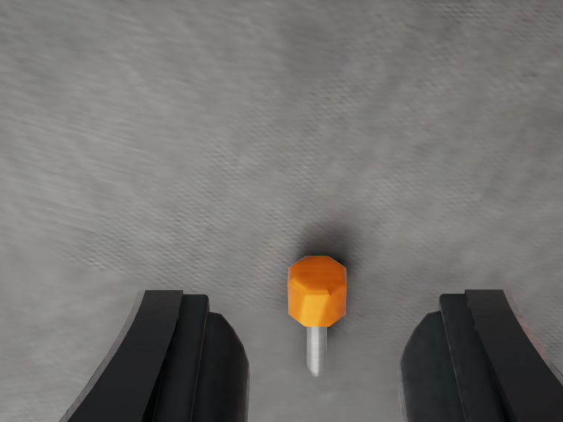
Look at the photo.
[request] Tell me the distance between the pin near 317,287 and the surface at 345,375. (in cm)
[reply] 4 centimeters
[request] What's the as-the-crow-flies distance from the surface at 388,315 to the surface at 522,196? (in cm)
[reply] 4 centimeters
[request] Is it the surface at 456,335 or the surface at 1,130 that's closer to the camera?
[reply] the surface at 456,335
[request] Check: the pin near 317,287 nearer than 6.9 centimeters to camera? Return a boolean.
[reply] false
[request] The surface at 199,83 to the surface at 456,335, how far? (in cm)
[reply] 6 centimeters
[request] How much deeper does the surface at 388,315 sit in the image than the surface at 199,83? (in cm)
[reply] 3 centimeters
